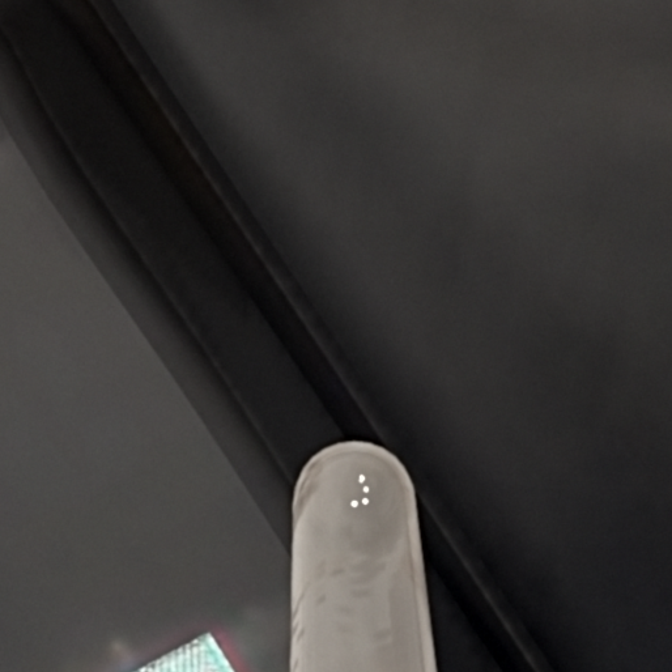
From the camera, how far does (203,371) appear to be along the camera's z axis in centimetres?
24.0

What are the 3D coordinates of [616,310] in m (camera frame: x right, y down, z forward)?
(0.052, -0.005, 0.317)

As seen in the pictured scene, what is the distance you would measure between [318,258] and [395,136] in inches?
1.03

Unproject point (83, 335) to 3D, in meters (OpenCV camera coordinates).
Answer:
(-0.035, 0.000, 0.237)

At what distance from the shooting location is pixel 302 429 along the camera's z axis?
0.270 meters

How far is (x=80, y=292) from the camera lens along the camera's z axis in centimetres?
23.5

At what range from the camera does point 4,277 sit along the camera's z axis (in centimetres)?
23.5

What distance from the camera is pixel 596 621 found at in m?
0.342

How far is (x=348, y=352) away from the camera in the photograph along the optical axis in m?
0.319

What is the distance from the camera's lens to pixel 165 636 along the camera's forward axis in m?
0.248

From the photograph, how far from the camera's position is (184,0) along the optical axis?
0.295 metres

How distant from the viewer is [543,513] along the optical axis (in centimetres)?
33.2

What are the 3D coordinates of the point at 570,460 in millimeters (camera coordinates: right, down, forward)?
(46, 24, 328)
